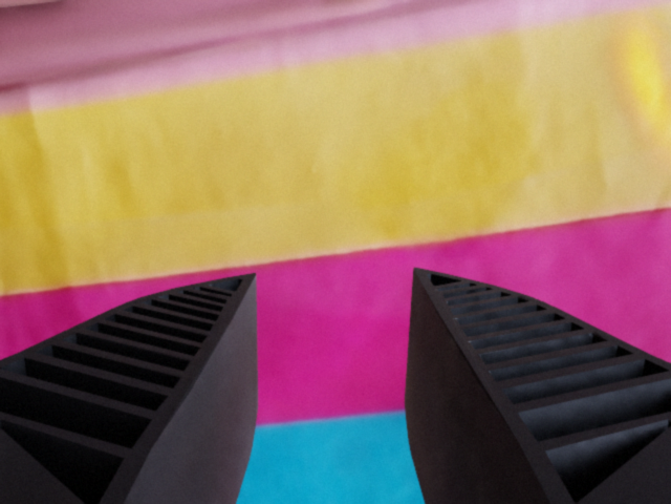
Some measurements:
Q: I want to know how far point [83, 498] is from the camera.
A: 5.2 cm
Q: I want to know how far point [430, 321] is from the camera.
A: 8.0 cm
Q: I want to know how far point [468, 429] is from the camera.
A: 6.3 cm
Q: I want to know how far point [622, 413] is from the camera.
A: 5.9 cm
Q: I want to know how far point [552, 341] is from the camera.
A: 6.9 cm
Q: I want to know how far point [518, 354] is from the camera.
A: 6.7 cm
